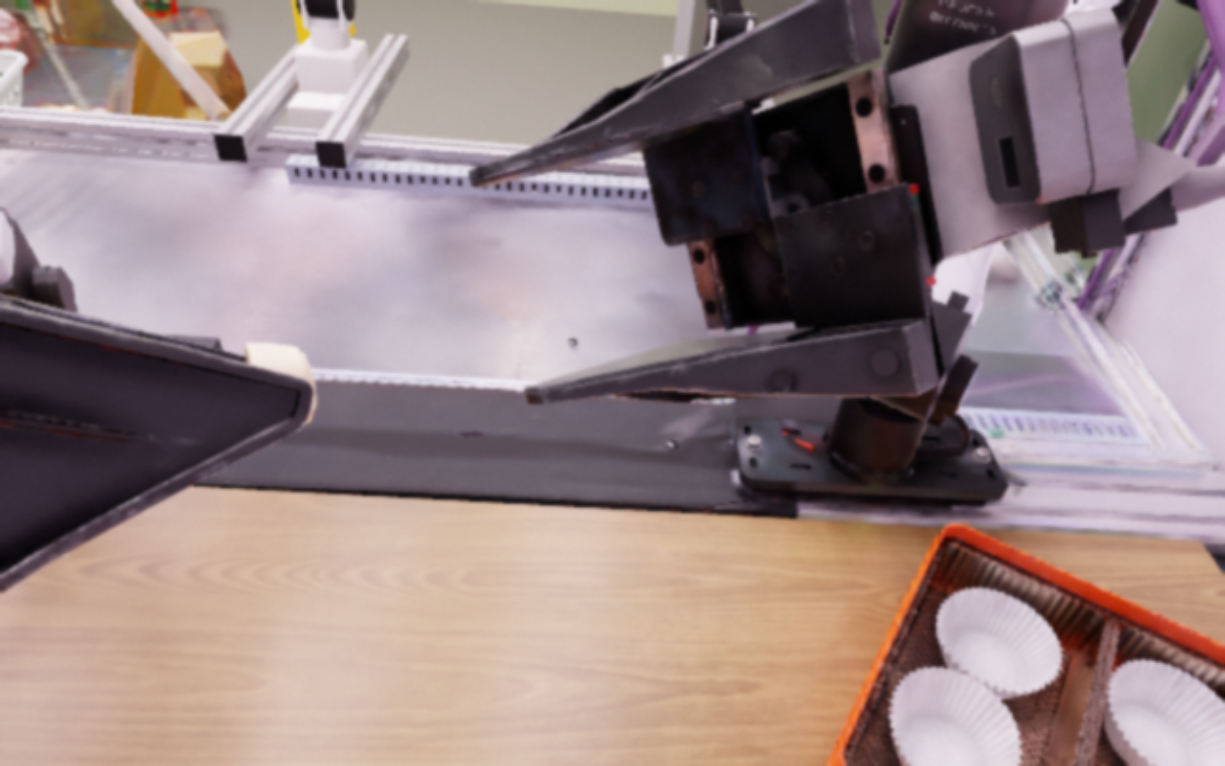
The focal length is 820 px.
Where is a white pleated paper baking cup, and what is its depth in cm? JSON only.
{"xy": [980, 625], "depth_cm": 52.9}
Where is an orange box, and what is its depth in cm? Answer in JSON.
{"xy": [1189, 638], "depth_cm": 47.7}
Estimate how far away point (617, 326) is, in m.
0.771
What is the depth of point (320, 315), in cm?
75.1
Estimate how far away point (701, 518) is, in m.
0.593
